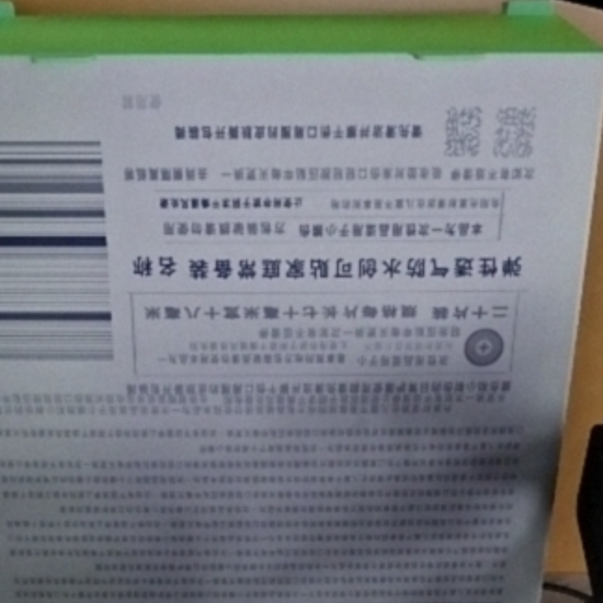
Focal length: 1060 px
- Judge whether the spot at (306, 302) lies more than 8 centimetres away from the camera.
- yes
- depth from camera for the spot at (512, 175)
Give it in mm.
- 114 millimetres or so.
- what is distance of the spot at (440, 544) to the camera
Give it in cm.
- I'd estimate 13 centimetres.
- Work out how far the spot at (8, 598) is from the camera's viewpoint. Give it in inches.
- Roughly 5 inches.
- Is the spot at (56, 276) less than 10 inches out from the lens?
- yes
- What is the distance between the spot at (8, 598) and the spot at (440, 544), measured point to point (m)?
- Straight line: 0.06 metres.
